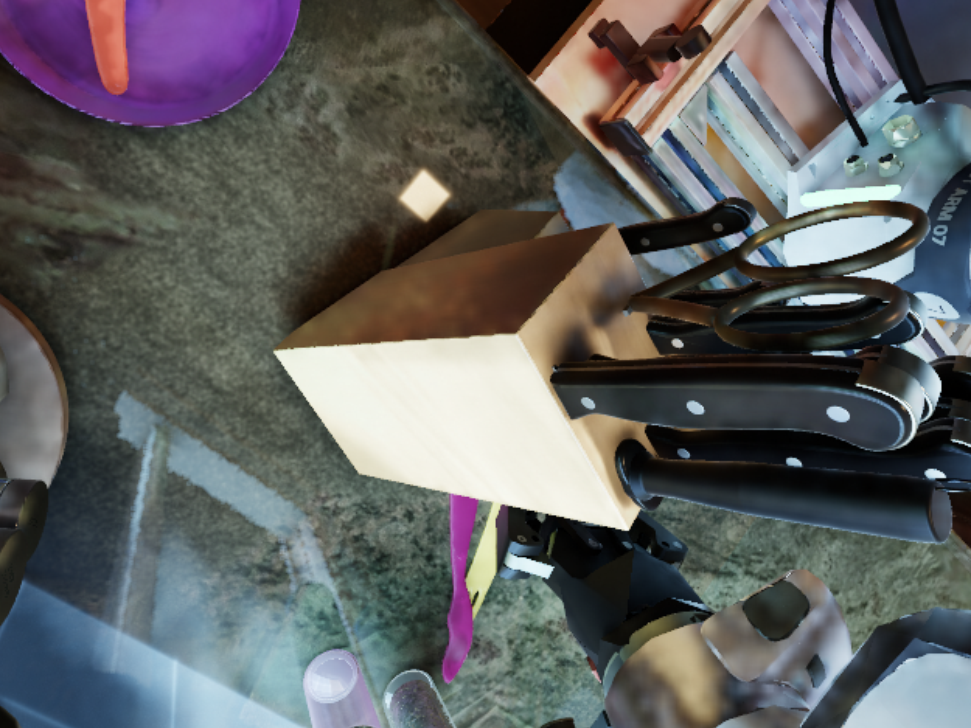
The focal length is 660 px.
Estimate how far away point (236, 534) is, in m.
0.46
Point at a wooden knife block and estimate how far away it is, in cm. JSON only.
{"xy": [432, 337], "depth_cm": 30.5}
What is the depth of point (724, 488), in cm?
25.5
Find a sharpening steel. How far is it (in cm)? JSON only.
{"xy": [866, 500], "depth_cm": 21.5}
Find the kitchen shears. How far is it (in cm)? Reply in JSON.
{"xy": [894, 315], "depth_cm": 21.1}
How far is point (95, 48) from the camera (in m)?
0.39
